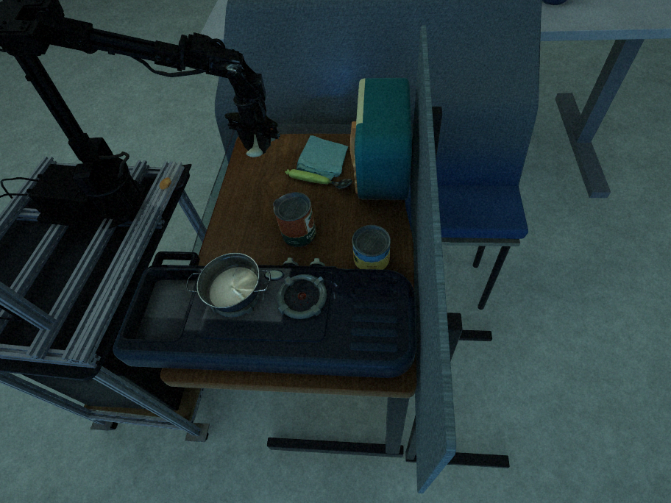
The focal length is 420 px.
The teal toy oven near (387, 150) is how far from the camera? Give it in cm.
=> 72.4 cm
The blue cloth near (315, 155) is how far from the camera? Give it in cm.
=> 92.9 cm
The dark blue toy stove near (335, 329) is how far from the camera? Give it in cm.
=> 65.1 cm
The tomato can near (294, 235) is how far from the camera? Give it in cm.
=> 76.9 cm
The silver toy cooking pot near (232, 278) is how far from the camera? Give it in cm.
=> 70.3 cm
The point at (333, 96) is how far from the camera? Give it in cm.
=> 101.2 cm
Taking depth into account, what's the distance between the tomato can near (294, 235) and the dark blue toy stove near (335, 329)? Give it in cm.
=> 20.3 cm
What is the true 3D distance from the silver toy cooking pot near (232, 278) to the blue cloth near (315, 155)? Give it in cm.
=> 36.4 cm
